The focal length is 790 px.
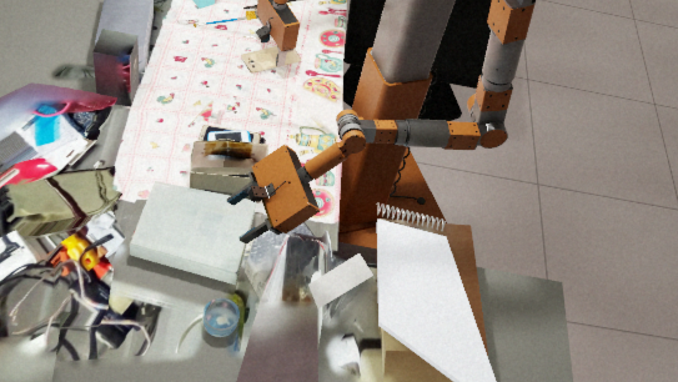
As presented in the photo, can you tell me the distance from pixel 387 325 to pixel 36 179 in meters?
0.86

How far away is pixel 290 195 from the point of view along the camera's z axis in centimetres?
155.9

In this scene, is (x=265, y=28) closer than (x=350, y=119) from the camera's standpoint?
No

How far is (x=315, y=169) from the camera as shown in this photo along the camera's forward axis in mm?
1558

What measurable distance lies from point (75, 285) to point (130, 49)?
0.58 meters

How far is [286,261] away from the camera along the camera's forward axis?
1.76 meters

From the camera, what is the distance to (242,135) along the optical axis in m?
1.95

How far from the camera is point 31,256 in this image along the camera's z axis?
5.561 ft

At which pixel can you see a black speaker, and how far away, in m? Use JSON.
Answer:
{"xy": [113, 80], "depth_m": 1.937}

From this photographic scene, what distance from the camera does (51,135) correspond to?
186.7 cm

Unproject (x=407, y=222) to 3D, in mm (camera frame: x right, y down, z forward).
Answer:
(157, 72, 1795)

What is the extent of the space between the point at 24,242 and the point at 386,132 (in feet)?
2.66

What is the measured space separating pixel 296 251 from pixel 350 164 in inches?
22.92

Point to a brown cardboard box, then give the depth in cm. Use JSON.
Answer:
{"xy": [466, 259], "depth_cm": 176.9}

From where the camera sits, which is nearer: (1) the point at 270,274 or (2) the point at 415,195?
(1) the point at 270,274

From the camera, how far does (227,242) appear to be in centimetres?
175.4

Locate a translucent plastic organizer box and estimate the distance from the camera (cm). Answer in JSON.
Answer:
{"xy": [182, 234], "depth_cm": 174.8}

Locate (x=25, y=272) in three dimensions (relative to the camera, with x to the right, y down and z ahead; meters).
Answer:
(-0.653, 0.170, 1.671)

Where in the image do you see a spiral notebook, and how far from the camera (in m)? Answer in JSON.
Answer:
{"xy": [421, 274], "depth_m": 1.705}

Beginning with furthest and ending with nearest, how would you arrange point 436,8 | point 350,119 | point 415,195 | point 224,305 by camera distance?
point 415,195, point 436,8, point 224,305, point 350,119

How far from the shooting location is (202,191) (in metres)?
1.82
